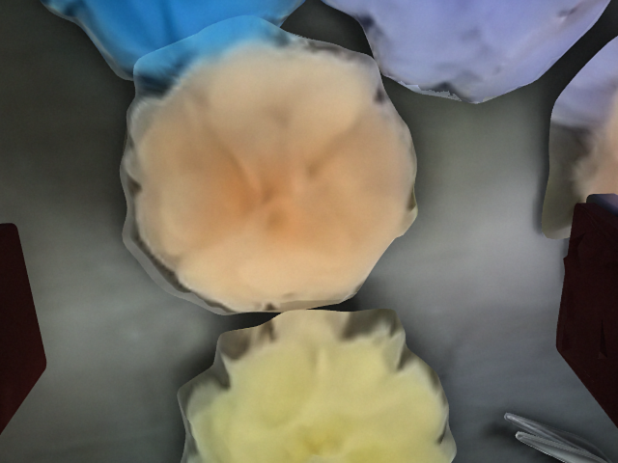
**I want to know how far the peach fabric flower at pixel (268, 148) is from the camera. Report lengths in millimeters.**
92 mm

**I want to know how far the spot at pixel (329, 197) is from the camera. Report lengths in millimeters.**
96 mm

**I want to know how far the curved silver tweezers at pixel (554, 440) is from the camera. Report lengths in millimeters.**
119 mm

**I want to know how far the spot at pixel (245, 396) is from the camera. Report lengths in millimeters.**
103 mm

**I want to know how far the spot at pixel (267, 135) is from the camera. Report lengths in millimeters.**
91 mm

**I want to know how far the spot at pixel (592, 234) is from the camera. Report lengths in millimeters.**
69 mm

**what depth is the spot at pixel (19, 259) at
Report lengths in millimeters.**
73 mm

